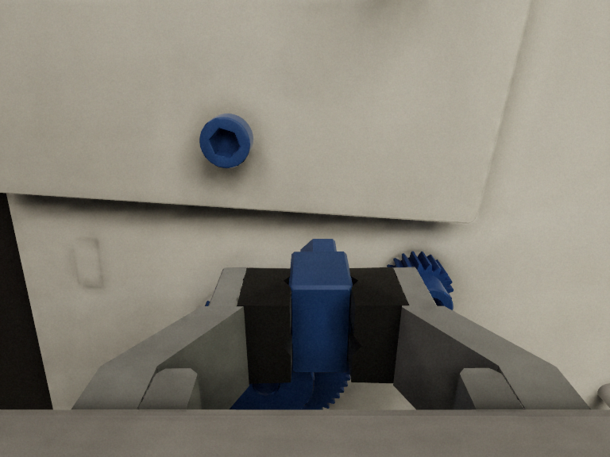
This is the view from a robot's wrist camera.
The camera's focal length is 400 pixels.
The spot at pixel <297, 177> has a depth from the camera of 119 mm.
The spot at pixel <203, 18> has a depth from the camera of 103 mm.
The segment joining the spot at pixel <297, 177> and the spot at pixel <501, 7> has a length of 68 mm.
